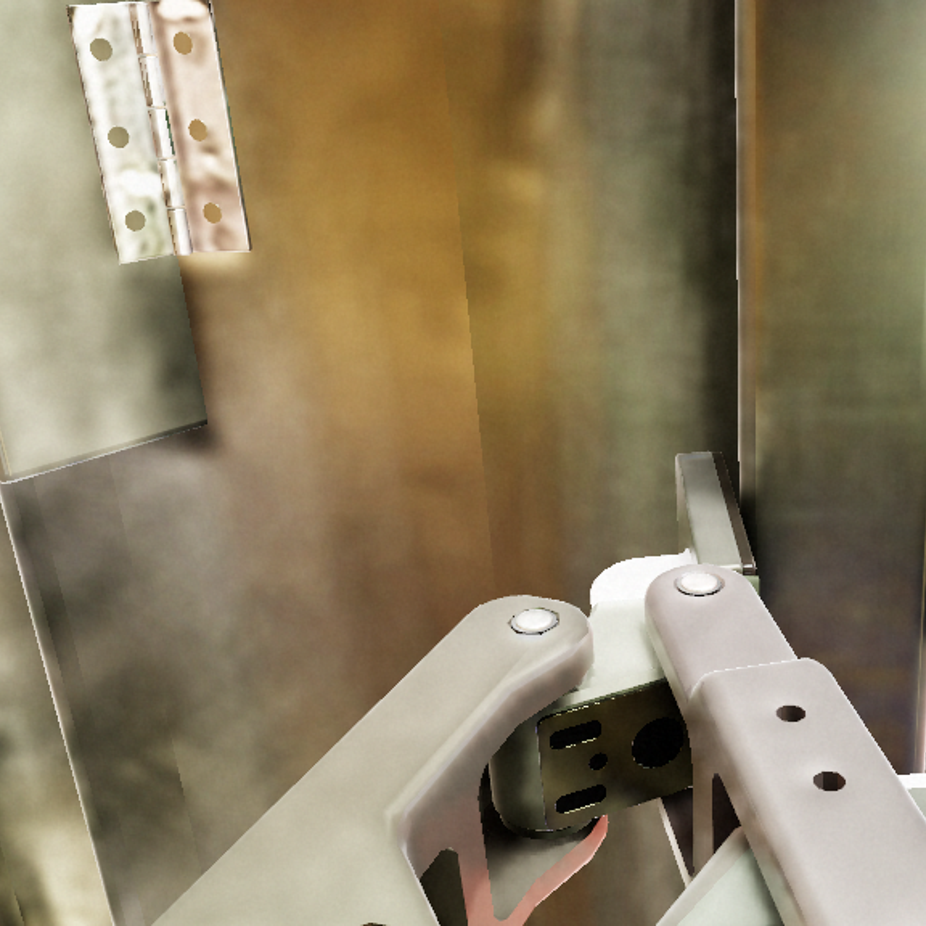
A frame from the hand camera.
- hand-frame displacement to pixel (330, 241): 76 millimetres to the left, 29 millimetres up and 47 millimetres forward
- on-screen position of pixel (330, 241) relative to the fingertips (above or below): above
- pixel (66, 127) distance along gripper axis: 45 millimetres
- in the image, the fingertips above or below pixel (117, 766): above
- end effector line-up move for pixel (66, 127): 118 millimetres to the left and 48 millimetres up
